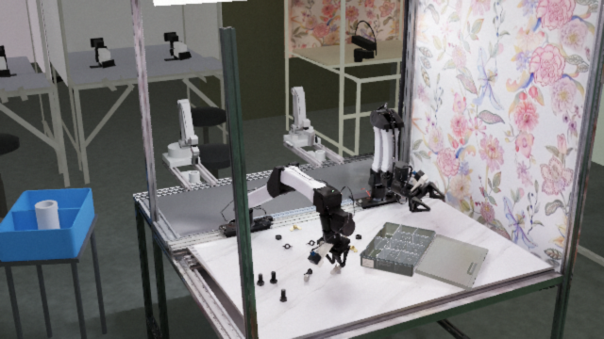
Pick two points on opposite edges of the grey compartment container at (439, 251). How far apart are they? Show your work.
Real size ≈ 40.2 cm
Edges: (370, 242), (481, 267)
Size in pixels = √((481 - 370)² + (267 - 242)²) = 114 px
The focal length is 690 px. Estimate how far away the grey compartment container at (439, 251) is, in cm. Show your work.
Distance = focal length × real size / size in pixels = 690 × 40.2 / 114 = 243.3 cm
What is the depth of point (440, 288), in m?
2.28
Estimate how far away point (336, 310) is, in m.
2.16
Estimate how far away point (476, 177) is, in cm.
283.0
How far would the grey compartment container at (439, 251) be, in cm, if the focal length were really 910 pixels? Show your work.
Distance = focal length × real size / size in pixels = 910 × 40.2 / 114 = 320.9 cm
